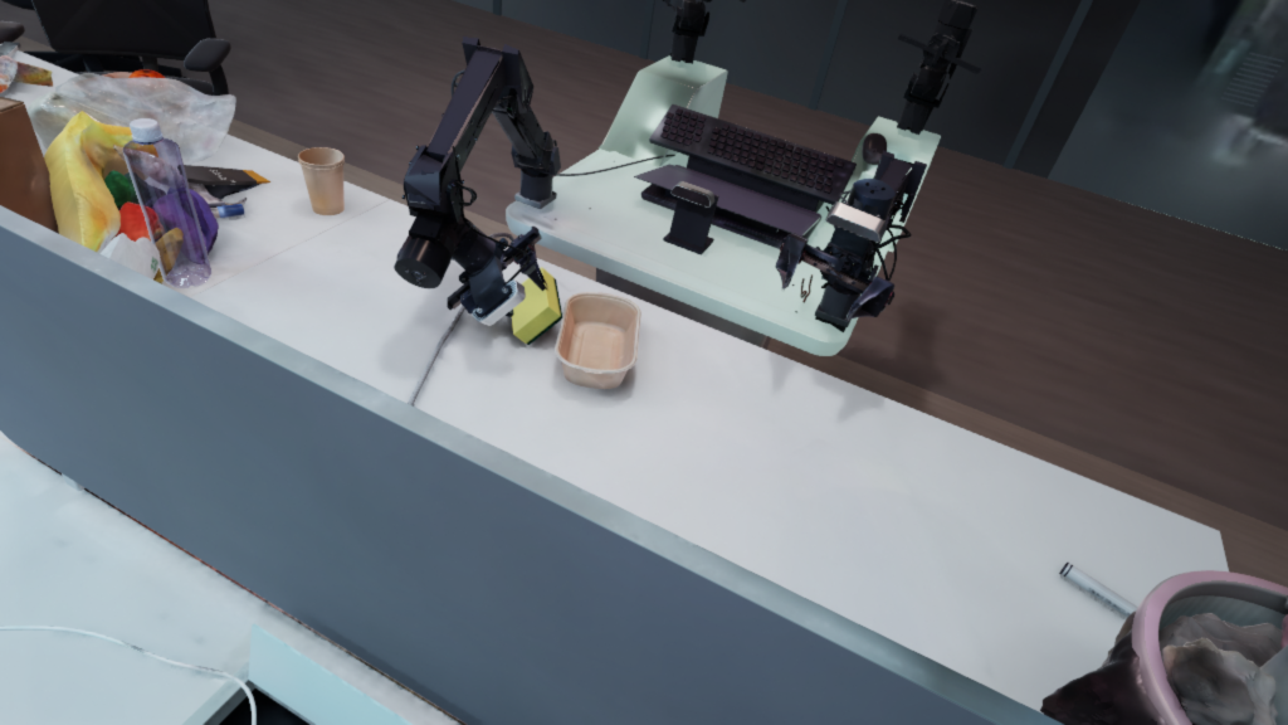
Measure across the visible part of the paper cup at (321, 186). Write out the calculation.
Real span ≈ 11.5 cm
Edges: (321, 147), (321, 215)
Apparent span = 215 - 147 = 68 px
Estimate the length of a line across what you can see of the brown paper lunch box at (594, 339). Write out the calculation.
Real span ≈ 11.2 cm
Edges: (558, 334), (637, 346)
Apparent span = √((637 - 558)² + (346 - 334)²) = 80 px
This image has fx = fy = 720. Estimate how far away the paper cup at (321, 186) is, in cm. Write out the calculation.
Distance from the camera = focal length · real span / apparent span = 720 · 11.5 / 68 = 121.8 cm
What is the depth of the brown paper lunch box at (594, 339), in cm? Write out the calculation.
Distance from the camera = focal length · real span / apparent span = 720 · 11.2 / 80 = 100.8 cm
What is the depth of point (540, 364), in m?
1.033
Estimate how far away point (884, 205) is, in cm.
102.5
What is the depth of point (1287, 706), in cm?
44.7
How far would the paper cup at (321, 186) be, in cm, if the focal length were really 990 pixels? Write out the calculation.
Distance from the camera = focal length · real span / apparent span = 990 · 11.5 / 68 = 167.4 cm
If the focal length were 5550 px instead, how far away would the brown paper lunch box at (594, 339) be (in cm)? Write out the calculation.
Distance from the camera = focal length · real span / apparent span = 5550 · 11.2 / 80 = 777.0 cm
